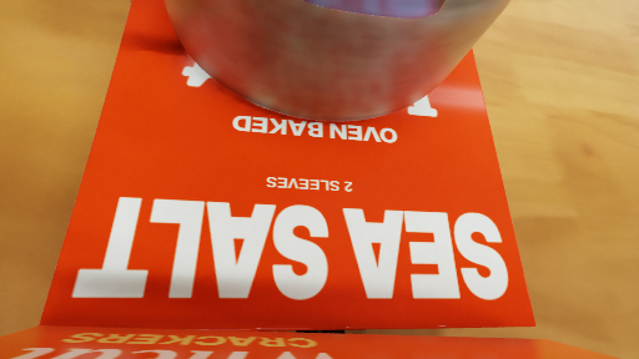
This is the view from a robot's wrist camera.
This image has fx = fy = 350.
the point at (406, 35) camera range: 78 mm.
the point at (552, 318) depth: 169 mm.
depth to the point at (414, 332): 155 mm.
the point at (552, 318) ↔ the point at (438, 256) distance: 106 mm.
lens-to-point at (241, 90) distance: 106 mm.
